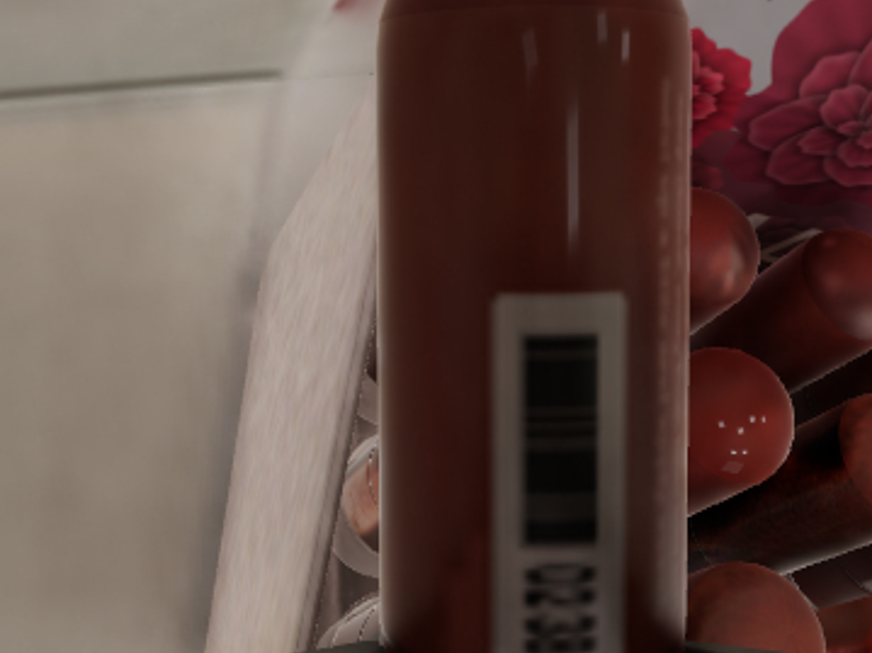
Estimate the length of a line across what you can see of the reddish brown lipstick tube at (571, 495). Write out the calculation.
Actual size ≈ 2.1 cm
Endpoints: (378, 495), (687, 495)
Apparent size = 687 - 378 = 309 px
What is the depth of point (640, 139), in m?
0.07
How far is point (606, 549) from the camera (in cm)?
6.7
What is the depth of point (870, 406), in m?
0.17
